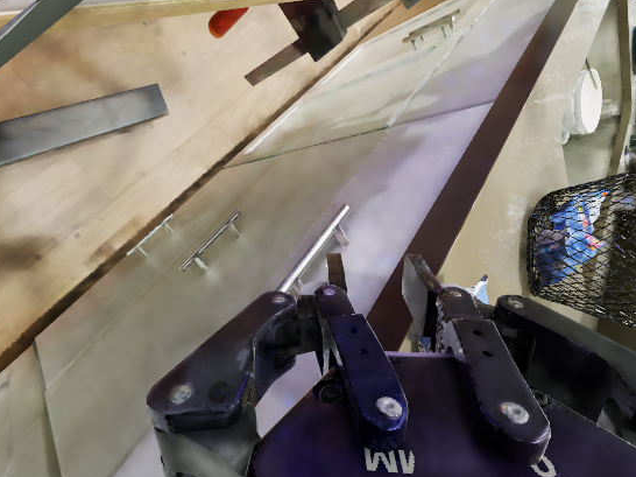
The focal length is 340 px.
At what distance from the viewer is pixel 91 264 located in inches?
34.72

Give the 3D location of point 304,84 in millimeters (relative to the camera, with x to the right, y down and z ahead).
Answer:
(-61, -627, 1379)

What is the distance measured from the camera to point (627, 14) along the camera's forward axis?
35.27 inches

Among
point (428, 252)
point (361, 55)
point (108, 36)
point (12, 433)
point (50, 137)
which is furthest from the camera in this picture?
point (361, 55)

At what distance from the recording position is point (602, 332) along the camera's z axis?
2.468 ft

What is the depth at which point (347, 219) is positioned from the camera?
1.336ft

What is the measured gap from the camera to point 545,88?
1.431ft

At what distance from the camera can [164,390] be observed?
79mm

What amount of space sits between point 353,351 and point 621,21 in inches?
49.98

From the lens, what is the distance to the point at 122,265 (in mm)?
758

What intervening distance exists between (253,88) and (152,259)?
0.80 metres

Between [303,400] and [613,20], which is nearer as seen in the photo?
[303,400]

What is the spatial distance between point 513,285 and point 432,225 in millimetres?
147

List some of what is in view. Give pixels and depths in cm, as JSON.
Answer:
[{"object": "cabinet door", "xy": [324, 118], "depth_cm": 84.9}]

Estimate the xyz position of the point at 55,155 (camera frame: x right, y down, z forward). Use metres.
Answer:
(-0.667, -0.208, 0.819)

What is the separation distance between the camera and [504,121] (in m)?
0.38

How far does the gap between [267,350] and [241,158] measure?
91.0cm

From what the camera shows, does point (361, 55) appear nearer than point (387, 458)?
No
